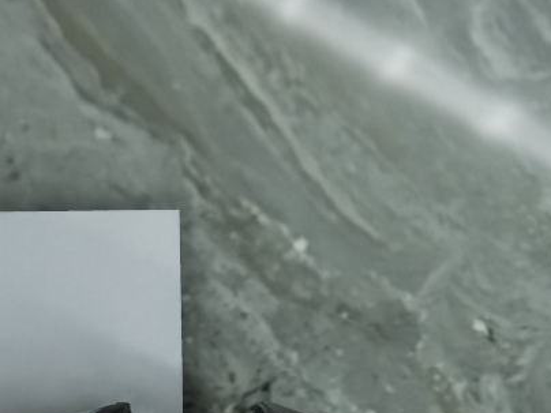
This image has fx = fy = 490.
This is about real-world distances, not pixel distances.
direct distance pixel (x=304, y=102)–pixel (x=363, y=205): 3 cm.
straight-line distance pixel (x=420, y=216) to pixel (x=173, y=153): 6 cm.
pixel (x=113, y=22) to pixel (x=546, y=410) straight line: 14 cm.
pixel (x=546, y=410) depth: 13 cm.
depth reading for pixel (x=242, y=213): 12 cm.
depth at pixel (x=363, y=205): 12 cm.
